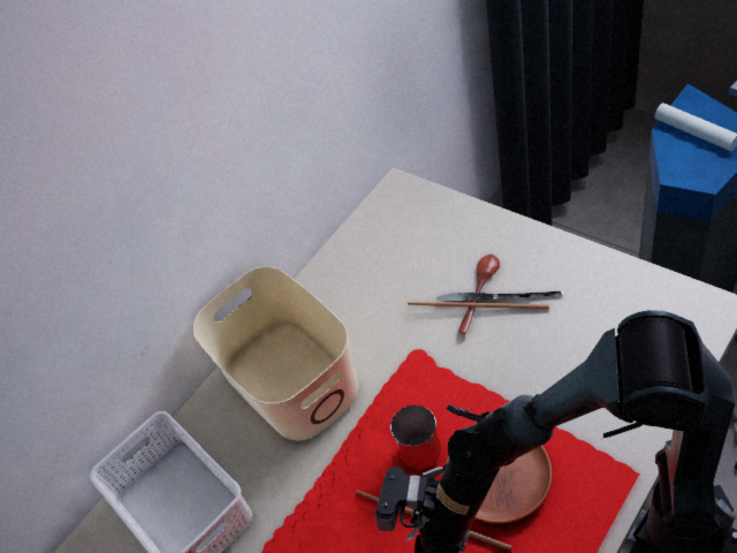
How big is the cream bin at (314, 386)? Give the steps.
True size: about 27.6 cm
Edges: (223, 290), (344, 411)
Size in pixels = sqrt((344 - 223)^2 + (411 - 290)^2) = 171 px
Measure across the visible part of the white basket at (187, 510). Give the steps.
True size: about 14.8 cm
Edges: (131, 532), (213, 459)
Size in pixels = sqrt((213 - 131)^2 + (532 - 459)^2) = 110 px
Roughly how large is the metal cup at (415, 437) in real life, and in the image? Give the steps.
True size: about 9.6 cm
Edges: (409, 405), (421, 468)
Size in pixels = sqrt((421 - 409)^2 + (468 - 405)^2) = 64 px
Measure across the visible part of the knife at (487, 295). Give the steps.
True size: about 20.8 cm
Edges: (437, 296), (563, 295)
Size in pixels = sqrt((563 - 437)^2 + (296 - 295)^2) = 126 px
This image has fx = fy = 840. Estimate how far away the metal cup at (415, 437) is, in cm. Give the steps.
Depth = focal length * true size / size in pixels = 840 * 9.6 / 64 = 126.0 cm
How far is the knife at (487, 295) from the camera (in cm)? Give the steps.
Depth = focal length * true size / size in pixels = 840 * 20.8 / 126 = 138.7 cm
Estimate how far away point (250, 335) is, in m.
1.449
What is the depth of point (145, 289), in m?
1.231
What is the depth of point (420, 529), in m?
1.035
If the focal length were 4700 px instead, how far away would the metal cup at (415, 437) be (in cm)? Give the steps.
Depth = focal length * true size / size in pixels = 4700 * 9.6 / 64 = 705.0 cm
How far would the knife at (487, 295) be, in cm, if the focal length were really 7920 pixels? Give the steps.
Depth = focal length * true size / size in pixels = 7920 * 20.8 / 126 = 1307.4 cm
